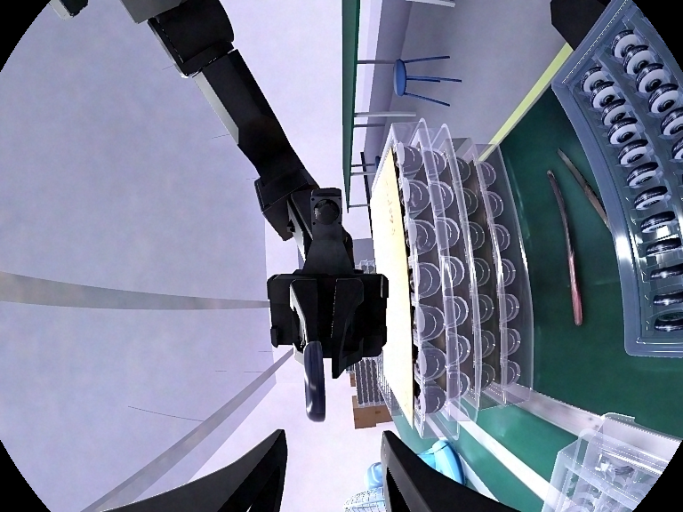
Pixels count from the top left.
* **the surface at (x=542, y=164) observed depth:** 26.4cm
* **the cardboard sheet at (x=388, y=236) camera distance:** 42.8cm
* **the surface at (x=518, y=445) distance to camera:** 29.9cm
